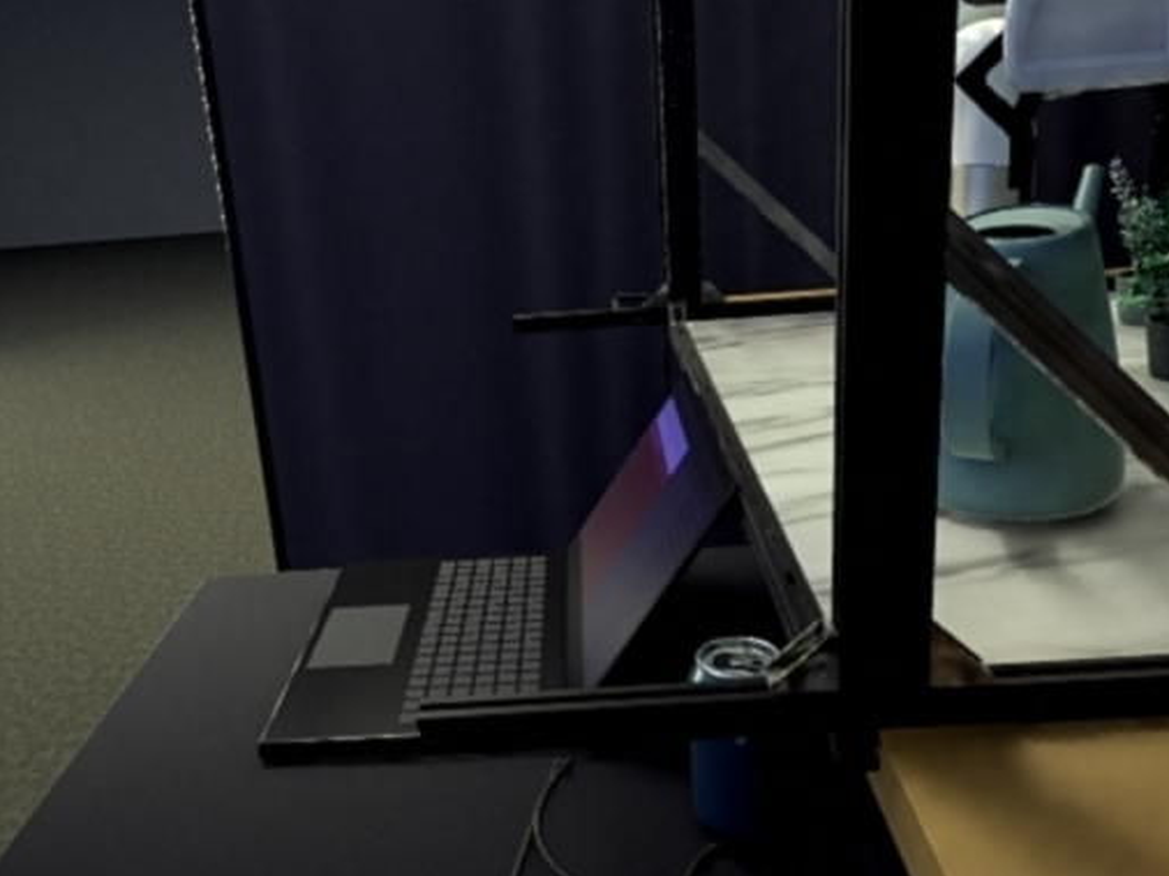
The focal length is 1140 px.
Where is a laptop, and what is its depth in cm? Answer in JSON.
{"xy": [373, 636], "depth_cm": 105.5}
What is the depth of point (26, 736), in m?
2.07
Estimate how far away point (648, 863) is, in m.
0.74
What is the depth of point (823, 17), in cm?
180.8
